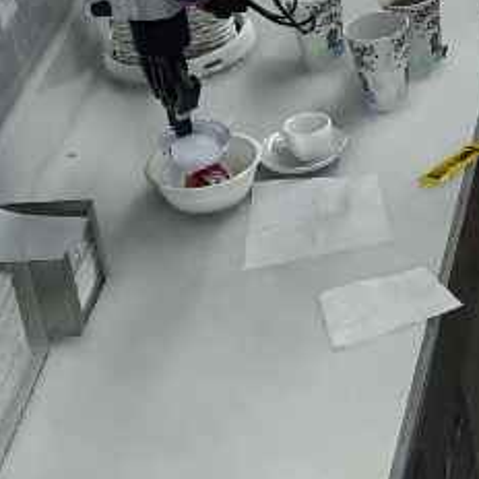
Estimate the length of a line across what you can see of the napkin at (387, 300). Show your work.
True size ≈ 14.8 cm
Endpoints: (326, 321), (441, 282)
Size in pixels = √((441 − 326)² + (321 − 282)²) = 121 px
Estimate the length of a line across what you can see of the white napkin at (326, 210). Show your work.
True size ≈ 17.4 cm
Endpoints: (248, 226), (381, 199)
Size in pixels = √((381 − 248)² + (226 − 199)²) = 136 px
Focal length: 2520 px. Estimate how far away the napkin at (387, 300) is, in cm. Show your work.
Depth = focal length × true size / size in pixels = 2520 × 14.8 / 121 = 308.2 cm
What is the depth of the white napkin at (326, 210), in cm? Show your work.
Depth = focal length × true size / size in pixels = 2520 × 17.4 / 136 = 322.4 cm
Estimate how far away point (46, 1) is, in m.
3.56
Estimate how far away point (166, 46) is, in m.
3.18
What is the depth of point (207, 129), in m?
3.27
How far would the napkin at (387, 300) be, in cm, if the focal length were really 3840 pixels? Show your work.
Depth = focal length × true size / size in pixels = 3840 × 14.8 / 121 = 469.7 cm
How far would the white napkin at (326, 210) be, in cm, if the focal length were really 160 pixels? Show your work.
Depth = focal length × true size / size in pixels = 160 × 17.4 / 136 = 20.5 cm
